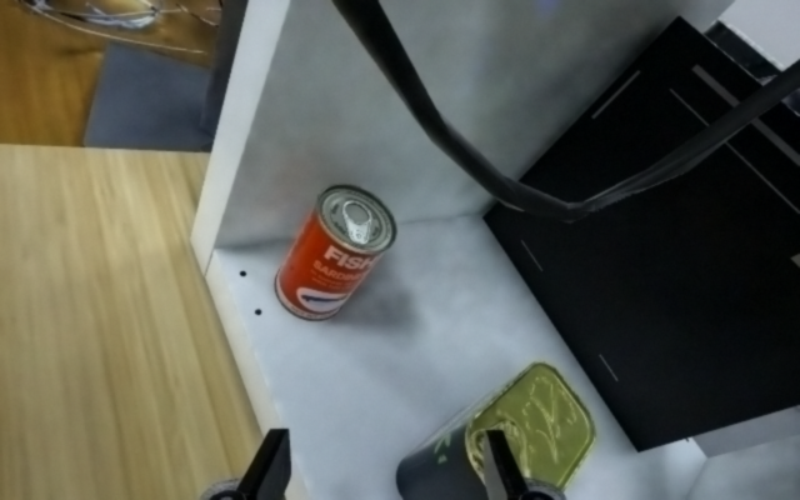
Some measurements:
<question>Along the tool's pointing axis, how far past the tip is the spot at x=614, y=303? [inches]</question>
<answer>around 8.4in</answer>
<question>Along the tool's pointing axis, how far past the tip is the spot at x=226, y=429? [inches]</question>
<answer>around 3.5in</answer>
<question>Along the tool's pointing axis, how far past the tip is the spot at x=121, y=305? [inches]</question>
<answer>around 4.4in</answer>
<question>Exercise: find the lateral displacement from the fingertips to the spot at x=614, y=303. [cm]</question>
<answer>right: 20.4cm</answer>
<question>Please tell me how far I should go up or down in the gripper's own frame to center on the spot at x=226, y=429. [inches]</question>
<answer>down: 1.9in</answer>
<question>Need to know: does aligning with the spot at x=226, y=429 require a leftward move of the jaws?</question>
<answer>yes</answer>
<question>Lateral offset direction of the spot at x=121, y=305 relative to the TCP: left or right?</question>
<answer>left</answer>
